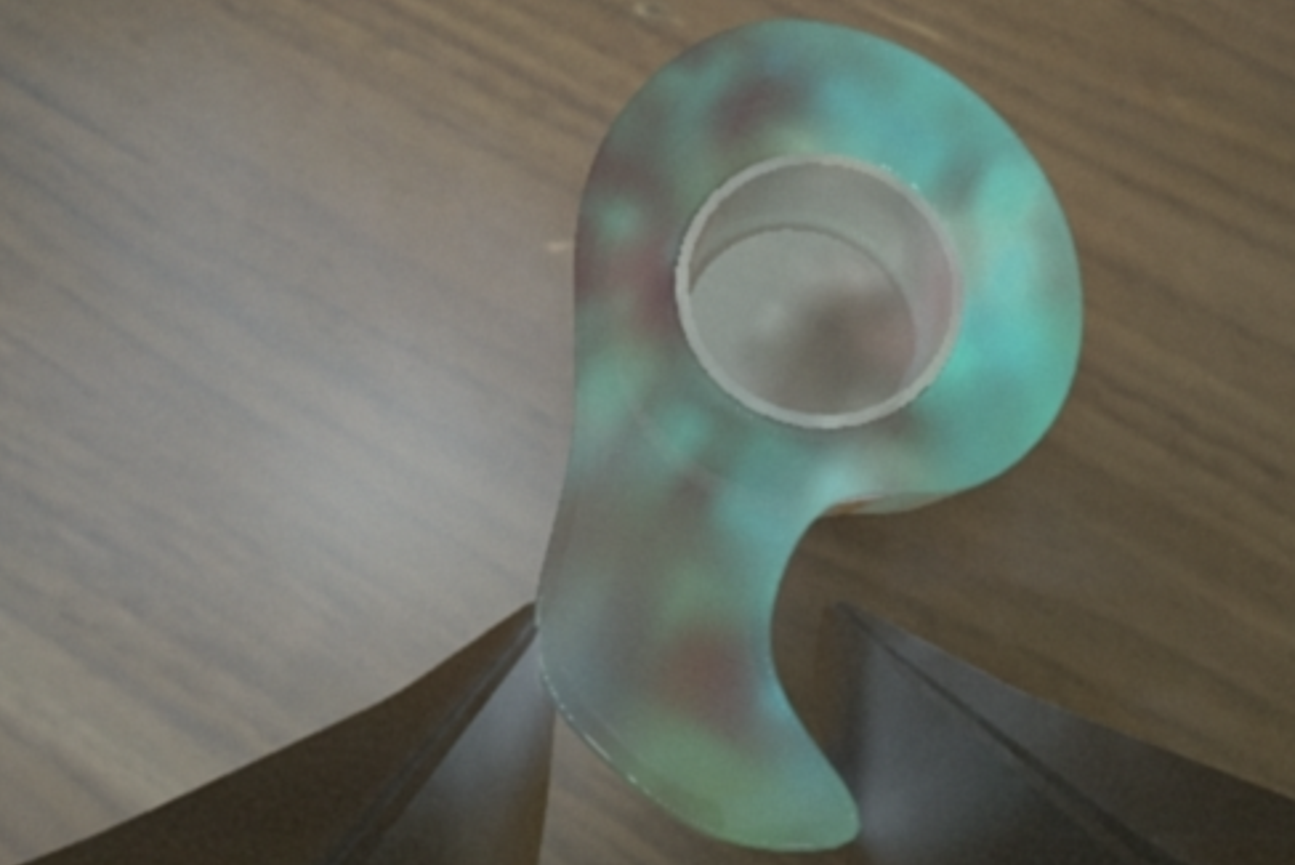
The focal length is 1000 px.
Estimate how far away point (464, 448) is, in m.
0.155
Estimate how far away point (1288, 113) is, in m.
0.165
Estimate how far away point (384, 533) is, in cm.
15.2
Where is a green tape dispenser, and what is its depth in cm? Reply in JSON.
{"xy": [740, 256], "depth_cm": 12.1}
